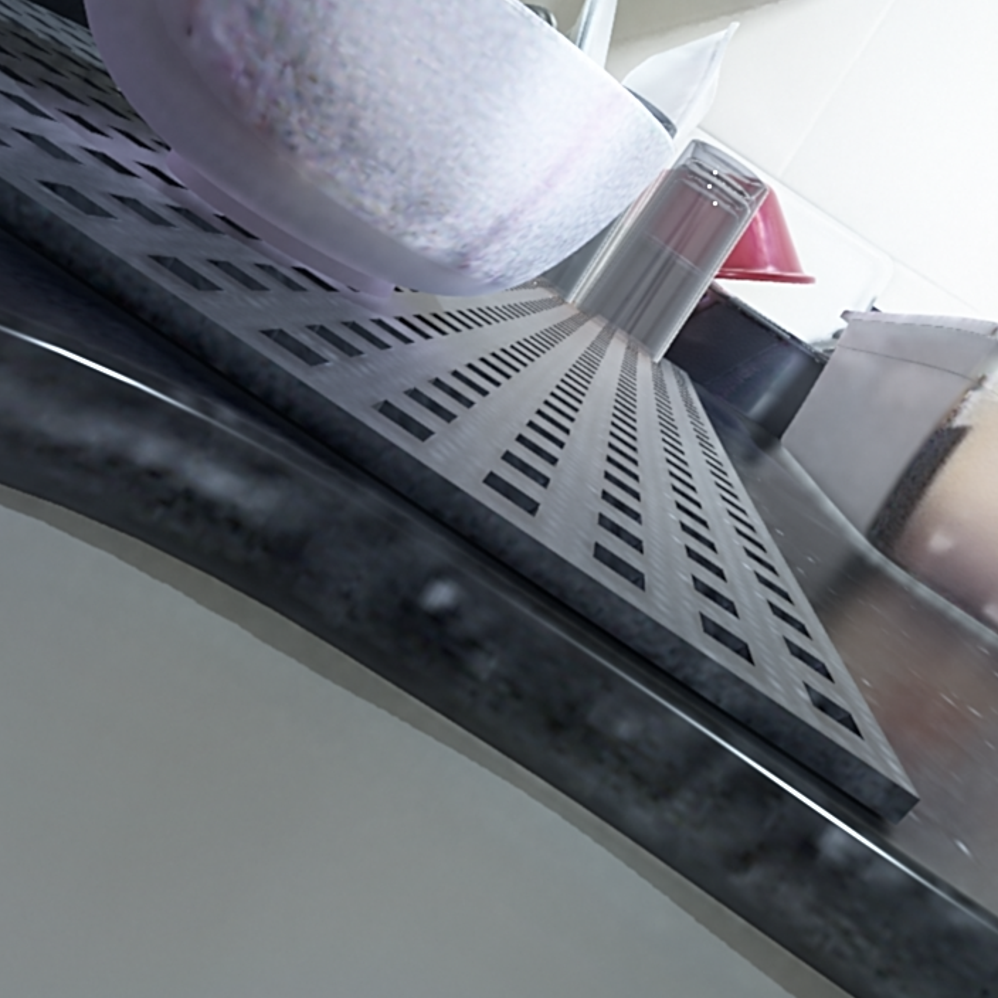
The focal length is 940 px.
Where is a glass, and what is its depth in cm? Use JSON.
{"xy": [661, 243], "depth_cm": 55.2}
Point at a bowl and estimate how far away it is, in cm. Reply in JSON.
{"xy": [355, 67], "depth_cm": 14.5}
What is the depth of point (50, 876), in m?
0.117
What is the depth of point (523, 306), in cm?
41.1
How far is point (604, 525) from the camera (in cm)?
15.2
